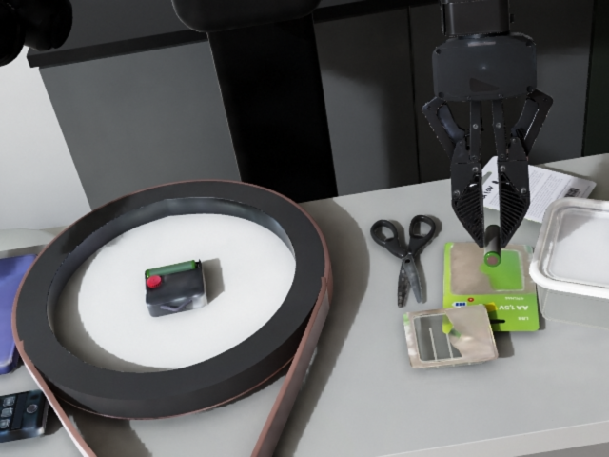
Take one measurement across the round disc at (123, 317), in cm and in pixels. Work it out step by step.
Actual span ≈ 30.1 cm
Endpoints: (11, 317), (326, 317)
Span in the image = 326 − 11 = 315 px
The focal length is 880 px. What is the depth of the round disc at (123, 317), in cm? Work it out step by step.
Depth = focal length × actual span ÷ span in the image = 880 × 30.1 ÷ 315 = 84.1 cm
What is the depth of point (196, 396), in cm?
74.0
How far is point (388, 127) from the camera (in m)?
2.024
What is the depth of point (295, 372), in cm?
74.8
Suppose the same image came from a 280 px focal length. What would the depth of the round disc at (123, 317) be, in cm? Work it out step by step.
Depth = focal length × actual span ÷ span in the image = 280 × 30.1 ÷ 315 = 26.8 cm
